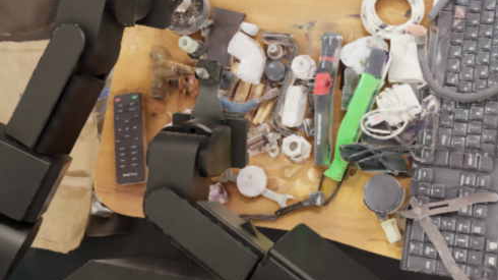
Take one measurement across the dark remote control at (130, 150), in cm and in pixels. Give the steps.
Real size: about 13.8 cm
Opposite edges: (128, 92), (132, 184)
Apparent size = sqrt((132 - 128)^2 + (184 - 92)^2) = 92 px
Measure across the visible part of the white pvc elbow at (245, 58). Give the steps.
Real size: about 5.9 cm
Opposite edges: (237, 77), (255, 40)
Apparent size = sqrt((255 - 237)^2 + (77 - 40)^2) = 41 px
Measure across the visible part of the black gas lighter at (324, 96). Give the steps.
Real size: about 18.7 cm
Opposite edges: (318, 164), (330, 31)
Apparent size = sqrt((330 - 318)^2 + (164 - 31)^2) = 134 px
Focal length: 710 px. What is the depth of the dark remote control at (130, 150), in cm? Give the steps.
Distance = focal length * real size / apparent size = 710 * 13.8 / 92 = 106.5 cm
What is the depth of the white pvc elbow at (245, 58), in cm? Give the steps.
Distance = focal length * real size / apparent size = 710 * 5.9 / 41 = 102.2 cm
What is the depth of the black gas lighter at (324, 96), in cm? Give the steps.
Distance = focal length * real size / apparent size = 710 * 18.7 / 134 = 99.1 cm
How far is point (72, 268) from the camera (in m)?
1.318
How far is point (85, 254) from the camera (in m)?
1.316
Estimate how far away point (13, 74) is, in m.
1.228
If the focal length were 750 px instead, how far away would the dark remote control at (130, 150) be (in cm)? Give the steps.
Distance = focal length * real size / apparent size = 750 * 13.8 / 92 = 112.5 cm
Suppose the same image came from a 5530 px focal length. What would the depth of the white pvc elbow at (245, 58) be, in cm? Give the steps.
Distance = focal length * real size / apparent size = 5530 * 5.9 / 41 = 795.8 cm
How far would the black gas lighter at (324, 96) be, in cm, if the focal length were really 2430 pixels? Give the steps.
Distance = focal length * real size / apparent size = 2430 * 18.7 / 134 = 339.1 cm
